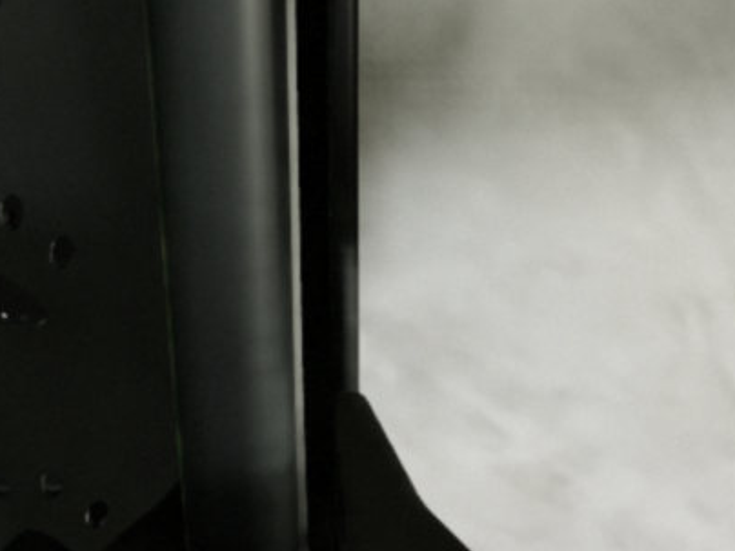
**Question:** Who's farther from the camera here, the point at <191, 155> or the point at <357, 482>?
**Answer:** the point at <357, 482>

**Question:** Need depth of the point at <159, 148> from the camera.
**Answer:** 9.1 centimeters

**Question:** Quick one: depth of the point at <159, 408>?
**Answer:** 20.2 centimeters

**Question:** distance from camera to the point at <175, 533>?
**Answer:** 11.4 centimeters

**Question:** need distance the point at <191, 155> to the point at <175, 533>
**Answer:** 3.9 centimeters

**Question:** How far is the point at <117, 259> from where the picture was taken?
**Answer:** 19.0 centimeters

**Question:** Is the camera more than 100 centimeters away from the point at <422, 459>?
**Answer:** no

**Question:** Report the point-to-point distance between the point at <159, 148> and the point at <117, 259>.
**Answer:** 10.1 centimeters

